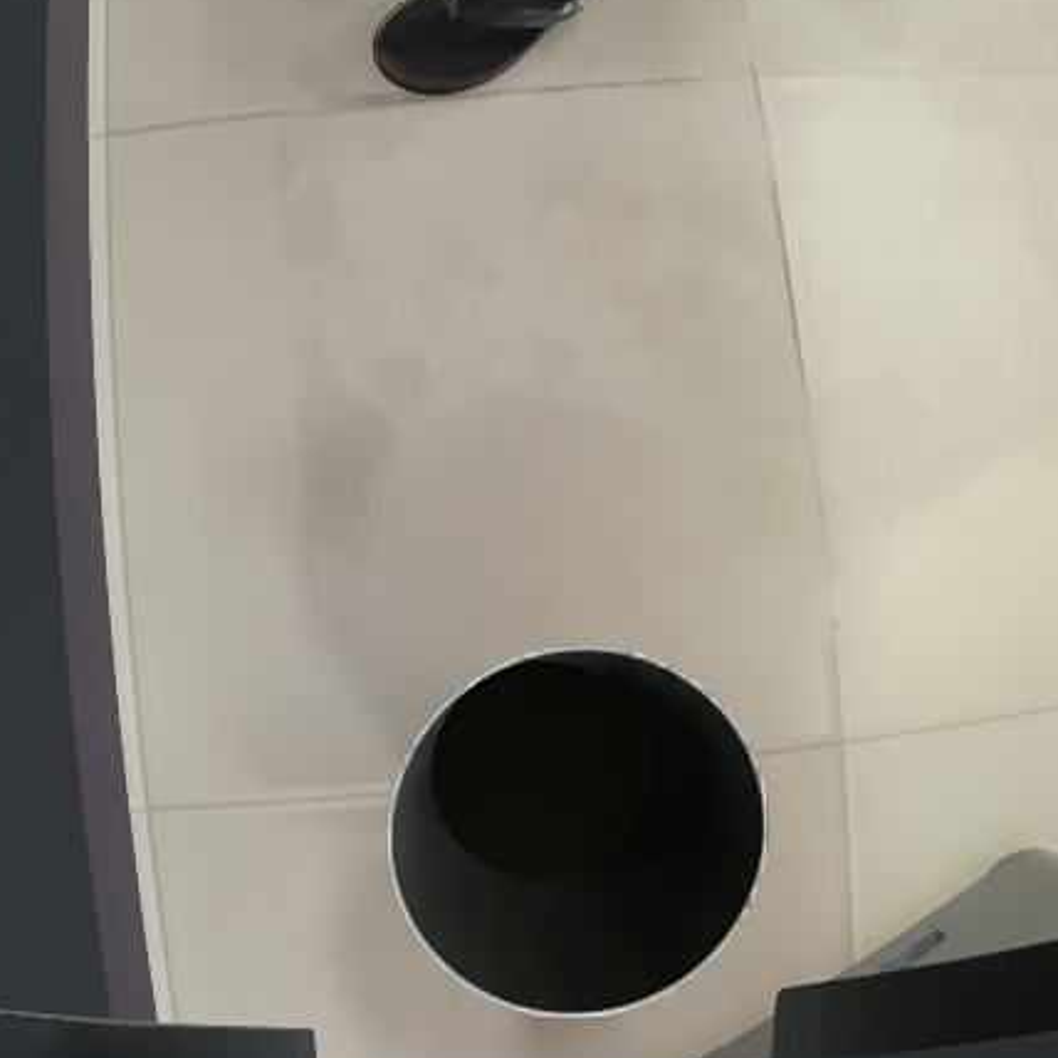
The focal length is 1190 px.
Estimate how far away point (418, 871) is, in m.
0.791
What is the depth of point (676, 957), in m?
0.728
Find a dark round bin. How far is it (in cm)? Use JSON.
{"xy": [564, 777], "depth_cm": 98.1}
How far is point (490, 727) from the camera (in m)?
0.984
